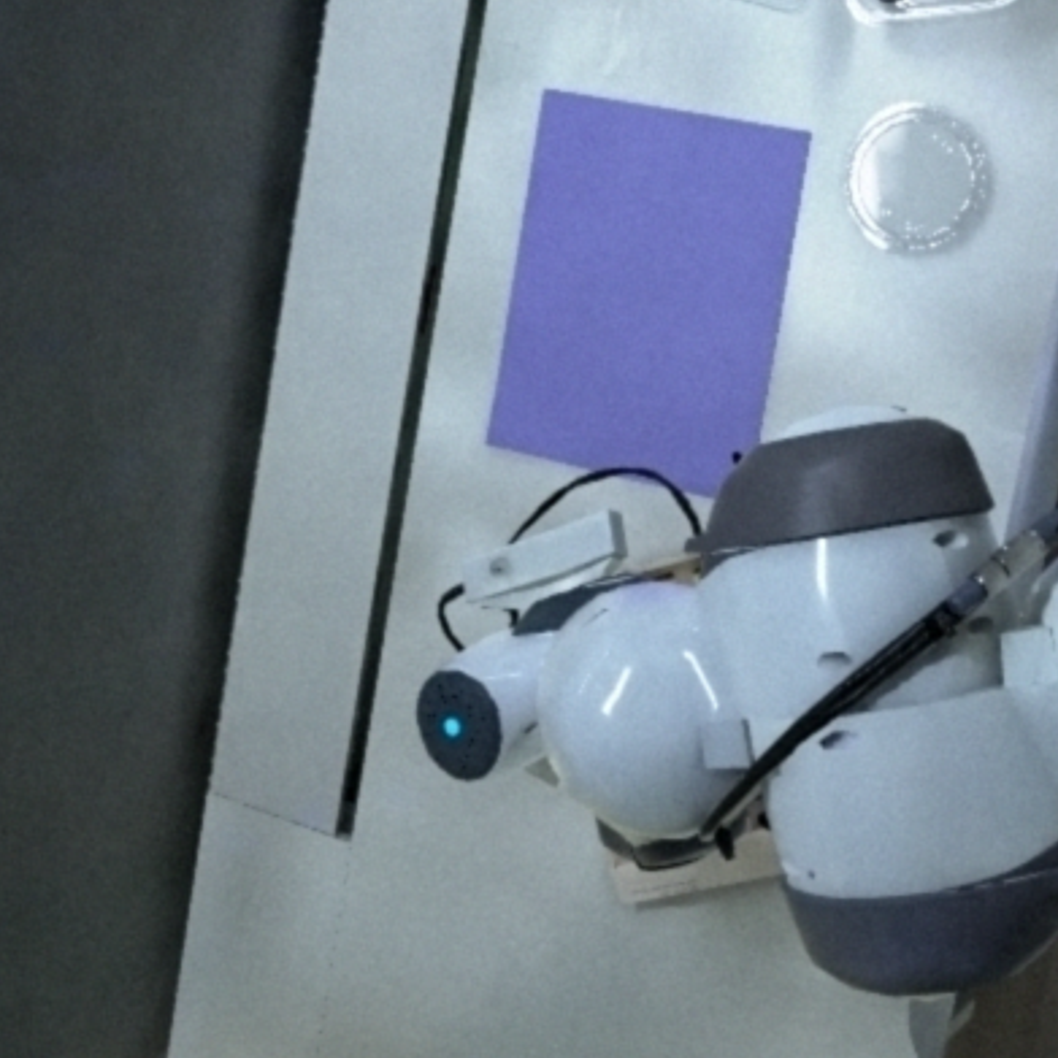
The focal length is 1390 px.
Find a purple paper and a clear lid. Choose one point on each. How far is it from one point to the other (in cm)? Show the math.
Purple paper: at (596, 307), depth ≈ 124.9 cm
Clear lid: at (899, 185), depth ≈ 115.4 cm
Offset across the image ≈ 27.8 cm
Depth offset = 124.9 - 115.4 = 9.5 cm
Straight-line distance = √(offset across the image² + depth offset²) = √(27.8² + 9.5²) = 29.4 cm
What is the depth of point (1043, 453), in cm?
113.0
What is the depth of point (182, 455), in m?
1.319
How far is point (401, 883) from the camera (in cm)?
133.7
